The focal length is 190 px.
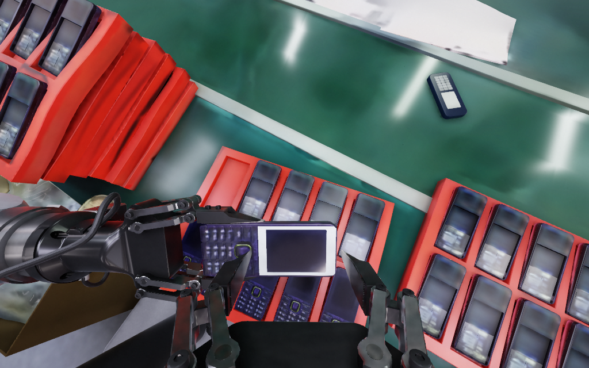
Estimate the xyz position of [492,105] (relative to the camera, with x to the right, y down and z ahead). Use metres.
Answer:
(0.471, -0.187, 0.465)

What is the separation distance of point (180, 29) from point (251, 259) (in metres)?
0.738

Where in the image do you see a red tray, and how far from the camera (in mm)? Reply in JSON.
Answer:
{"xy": [53, 112], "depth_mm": 295}

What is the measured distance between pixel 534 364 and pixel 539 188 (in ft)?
1.046

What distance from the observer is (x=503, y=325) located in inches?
12.38

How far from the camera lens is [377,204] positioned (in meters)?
0.366

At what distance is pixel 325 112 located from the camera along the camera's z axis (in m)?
0.480

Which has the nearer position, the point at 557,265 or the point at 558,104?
the point at 557,265

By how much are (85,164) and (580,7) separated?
50.09 inches

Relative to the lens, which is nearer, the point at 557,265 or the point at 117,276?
the point at 557,265

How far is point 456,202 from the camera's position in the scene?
1.194 ft

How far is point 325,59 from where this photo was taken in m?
0.529

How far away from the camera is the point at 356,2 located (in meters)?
0.578

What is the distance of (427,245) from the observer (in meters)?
0.354

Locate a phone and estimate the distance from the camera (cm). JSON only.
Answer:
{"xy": [443, 85], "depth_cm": 47.1}

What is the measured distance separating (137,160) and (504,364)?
75.3 cm

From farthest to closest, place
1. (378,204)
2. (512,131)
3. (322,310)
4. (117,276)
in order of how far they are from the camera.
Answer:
1. (117,276)
2. (512,131)
3. (378,204)
4. (322,310)

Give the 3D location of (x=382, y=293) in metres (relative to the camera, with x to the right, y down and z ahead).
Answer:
(0.043, 0.054, 0.096)

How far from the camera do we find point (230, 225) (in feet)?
0.593
